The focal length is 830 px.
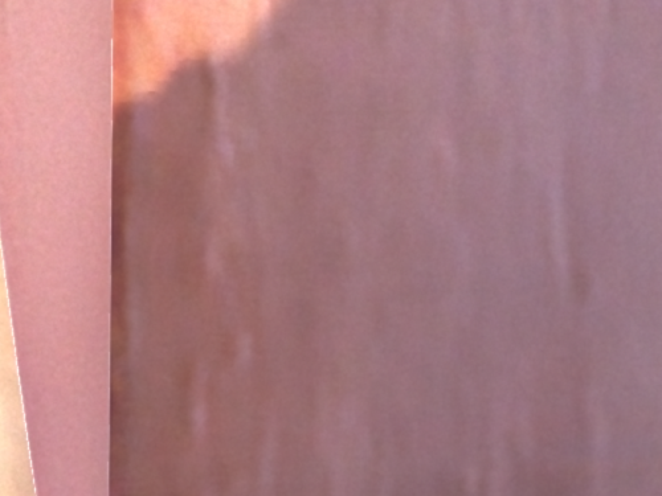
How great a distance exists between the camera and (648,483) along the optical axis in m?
0.076

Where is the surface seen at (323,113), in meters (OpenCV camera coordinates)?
(-0.001, -0.013, 0.081)

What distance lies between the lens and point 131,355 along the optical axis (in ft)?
0.266

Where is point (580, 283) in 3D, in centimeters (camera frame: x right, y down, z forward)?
(2.4, 0.3, 7.8)

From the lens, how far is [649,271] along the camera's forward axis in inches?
3.06

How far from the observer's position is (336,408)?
3.12 inches

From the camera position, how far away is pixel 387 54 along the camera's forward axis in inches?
3.20

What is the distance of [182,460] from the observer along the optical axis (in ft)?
0.263

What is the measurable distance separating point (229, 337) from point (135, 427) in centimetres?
1.2

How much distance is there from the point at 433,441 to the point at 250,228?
27 millimetres

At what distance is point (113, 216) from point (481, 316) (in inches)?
1.45

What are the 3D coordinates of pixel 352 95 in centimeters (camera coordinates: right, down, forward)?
(0.2, -1.5, 8.1)

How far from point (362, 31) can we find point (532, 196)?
23 millimetres

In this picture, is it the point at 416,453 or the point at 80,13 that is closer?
the point at 416,453

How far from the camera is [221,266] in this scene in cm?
8.1

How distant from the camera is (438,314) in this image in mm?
79

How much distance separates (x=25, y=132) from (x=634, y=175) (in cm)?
9.6

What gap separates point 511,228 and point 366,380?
2.0cm

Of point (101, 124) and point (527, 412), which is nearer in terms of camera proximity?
point (527, 412)

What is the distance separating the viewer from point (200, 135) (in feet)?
0.270

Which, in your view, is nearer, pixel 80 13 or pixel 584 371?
pixel 584 371
